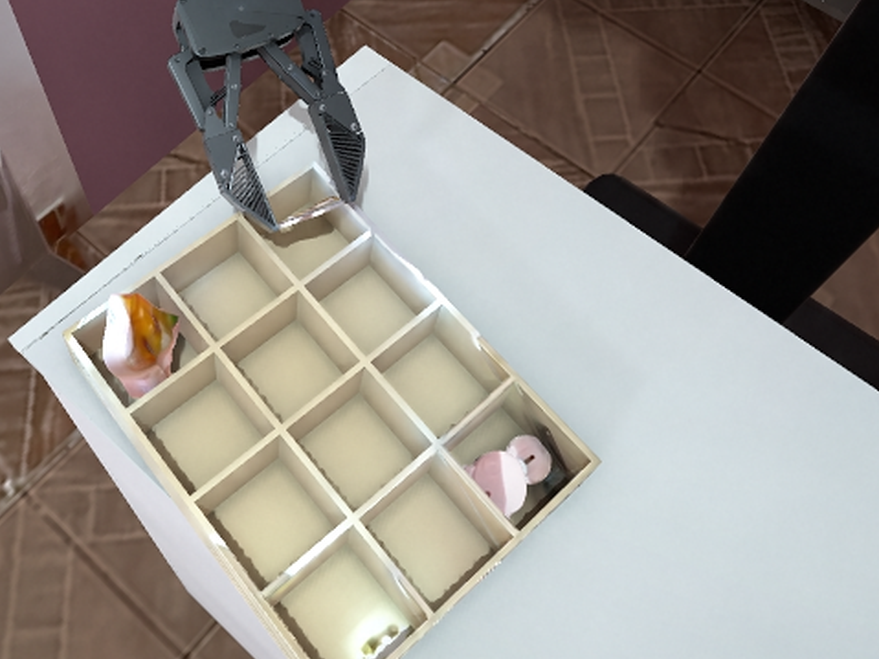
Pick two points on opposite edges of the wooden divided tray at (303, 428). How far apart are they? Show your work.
Actual size ≈ 29.9 cm
Edges: (158, 268), (468, 592)
Apparent size = √((468 - 158)² + (592 - 268)²) = 448 px
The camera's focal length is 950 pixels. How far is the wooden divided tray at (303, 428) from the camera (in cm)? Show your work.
Depth = focal length · actual size / apparent size = 950 · 29.9 / 448 = 63.4 cm
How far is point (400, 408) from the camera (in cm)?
61.5
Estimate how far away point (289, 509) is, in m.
0.624
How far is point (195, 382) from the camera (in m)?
0.646
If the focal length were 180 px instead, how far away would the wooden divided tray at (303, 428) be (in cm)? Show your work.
Depth = focal length · actual size / apparent size = 180 · 29.9 / 448 = 12.0 cm
